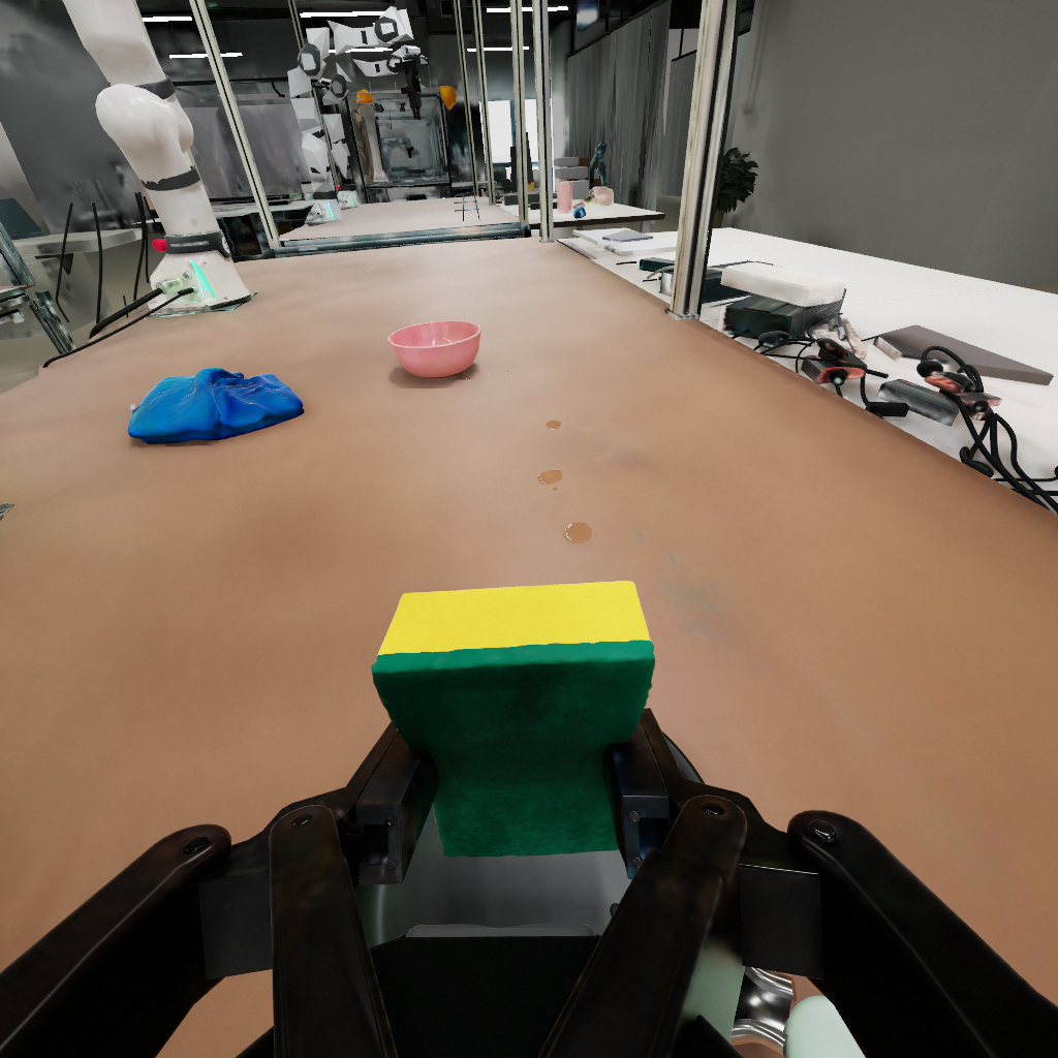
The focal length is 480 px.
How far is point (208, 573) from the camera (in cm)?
39.1
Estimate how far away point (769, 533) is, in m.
0.40
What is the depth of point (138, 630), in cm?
34.5
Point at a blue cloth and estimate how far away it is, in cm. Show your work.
Location: (163, 419)
Edges: (130, 409), (300, 398)
Size in pixels = sqrt((300 - 130)^2 + (409 - 398)^2) = 170 px
Actual size ≈ 21.2 cm
Depth = focal length * actual size / size in pixels = 480 * 21.2 / 170 = 59.9 cm
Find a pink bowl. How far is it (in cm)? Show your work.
Location: (421, 354)
Edges: (392, 349), (478, 349)
Size in pixels = 478 - 392 = 86 px
Actual size ≈ 12.1 cm
Depth = focal length * actual size / size in pixels = 480 * 12.1 / 86 = 67.5 cm
